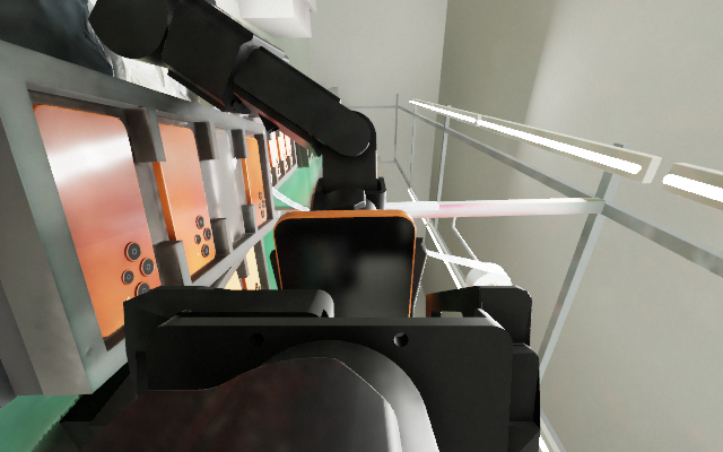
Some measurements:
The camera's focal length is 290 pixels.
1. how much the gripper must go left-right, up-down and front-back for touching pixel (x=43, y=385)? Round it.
Should be 21 cm to the left, 6 cm down and 1 cm forward.
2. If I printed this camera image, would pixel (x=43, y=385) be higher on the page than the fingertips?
No.
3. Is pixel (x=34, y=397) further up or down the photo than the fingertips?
In the photo, pixel (x=34, y=397) appears further down.
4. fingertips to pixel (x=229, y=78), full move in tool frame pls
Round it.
The TCP reaches pixel (x=229, y=78) after a tool-frame translation of 12 cm to the left, 19 cm up and 13 cm forward.
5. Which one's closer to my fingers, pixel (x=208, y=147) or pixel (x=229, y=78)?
closer: pixel (x=229, y=78)
